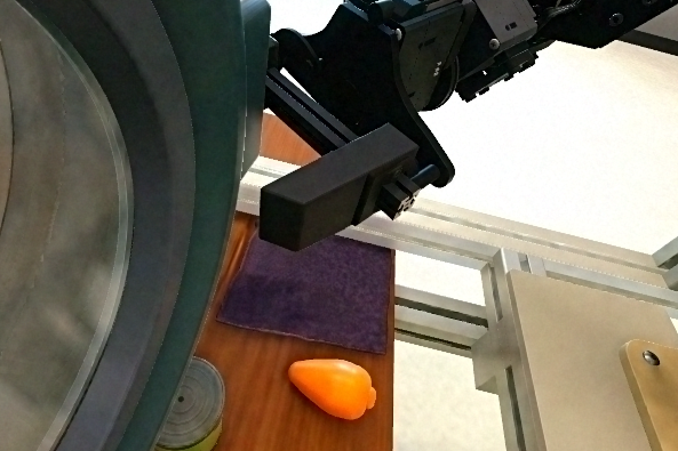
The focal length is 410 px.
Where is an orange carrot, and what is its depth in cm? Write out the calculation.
Location: (337, 395)
Edge pixels: (298, 389), (373, 389)
Size in pixels = 373 − 298 = 75 px
True size ≈ 4.8 cm
Depth = focal length × true size / size in pixels = 410 × 4.8 / 75 = 26.2 cm
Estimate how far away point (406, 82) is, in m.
0.149
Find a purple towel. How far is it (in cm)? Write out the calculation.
Location: (317, 281)
Edge pixels: (237, 270), (388, 304)
Size in pixels = √((388 − 237)² + (304 − 270)²) = 155 px
True size ≈ 12.2 cm
Depth = focal length × true size / size in pixels = 410 × 12.2 / 155 = 32.3 cm
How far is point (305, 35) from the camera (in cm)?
15.8
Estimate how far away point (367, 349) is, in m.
0.297
